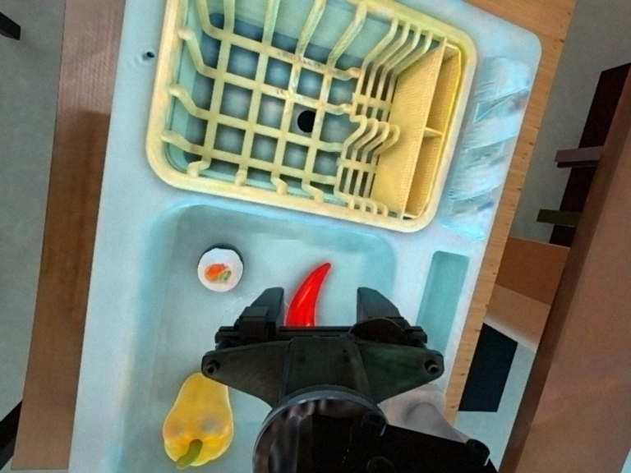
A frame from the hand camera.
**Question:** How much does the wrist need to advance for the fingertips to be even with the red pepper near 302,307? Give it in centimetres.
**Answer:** About 5.7 centimetres, forward only.

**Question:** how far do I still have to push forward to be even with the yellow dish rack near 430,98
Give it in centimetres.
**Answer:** Roughly 2.8 centimetres ahead of the tips.

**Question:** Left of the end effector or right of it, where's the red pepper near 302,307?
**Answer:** Going by the photo, left.

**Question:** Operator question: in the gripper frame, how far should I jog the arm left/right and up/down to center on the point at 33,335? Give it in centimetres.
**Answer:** The alignment correction needed for the point at 33,335 in the gripper's own frame is 24.0 centimetres left and 5.1 centimetres down.

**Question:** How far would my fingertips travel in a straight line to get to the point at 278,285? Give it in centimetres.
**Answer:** Close to 8.1 centimetres.

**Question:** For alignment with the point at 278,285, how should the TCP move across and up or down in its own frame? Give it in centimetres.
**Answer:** The in-plane displacement from the gripper axis to the point at 278,285 amounts to 3.5 centimetres left and 1.1 centimetres down.

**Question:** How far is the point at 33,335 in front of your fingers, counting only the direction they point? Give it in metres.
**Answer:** I'd say 0.061 metres.

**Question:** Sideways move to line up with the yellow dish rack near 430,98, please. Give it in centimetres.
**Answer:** My estimate is 7.0 centimetres right.

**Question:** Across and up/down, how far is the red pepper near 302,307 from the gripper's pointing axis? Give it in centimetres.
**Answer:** The gripper should go 1.3 centimetres left and 2.5 centimetres down.

